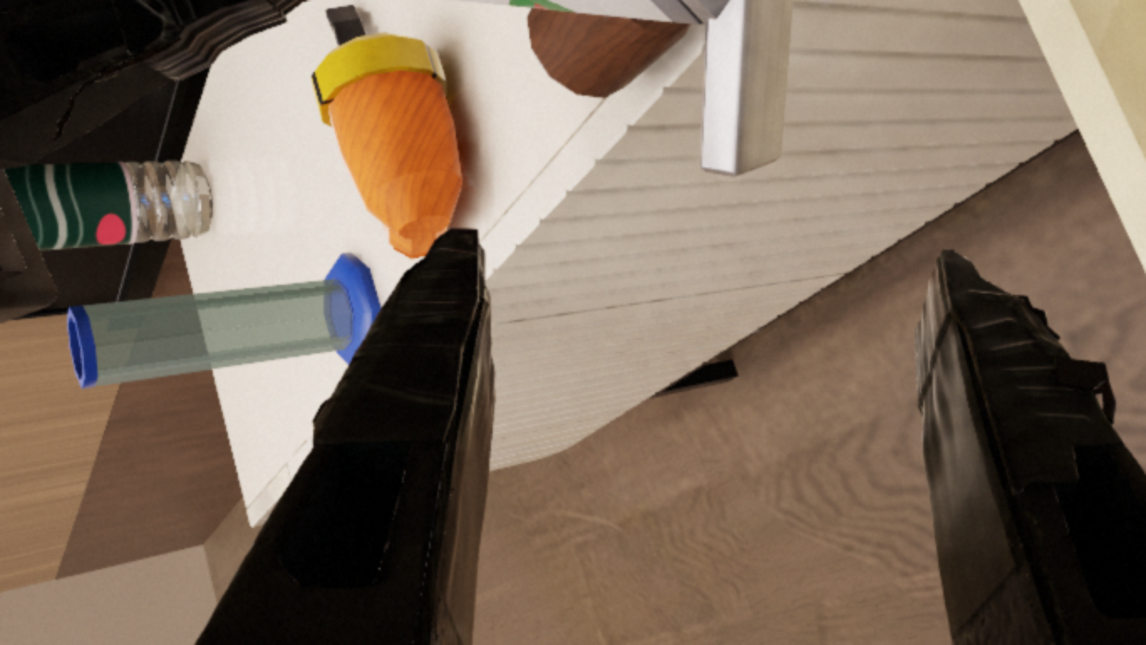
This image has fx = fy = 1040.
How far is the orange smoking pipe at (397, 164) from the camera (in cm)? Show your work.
Real size ≈ 4.7 cm
Edges: (351, 180), (457, 146)
Size in pixels = sqrt((457 - 351)^2 + (180 - 146)^2) = 111 px
Distance from the camera = focal length * real size / size in pixels = 1040 * 4.7 / 111 = 44.0 cm
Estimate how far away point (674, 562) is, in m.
1.133
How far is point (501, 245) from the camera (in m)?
0.456
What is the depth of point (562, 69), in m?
0.333
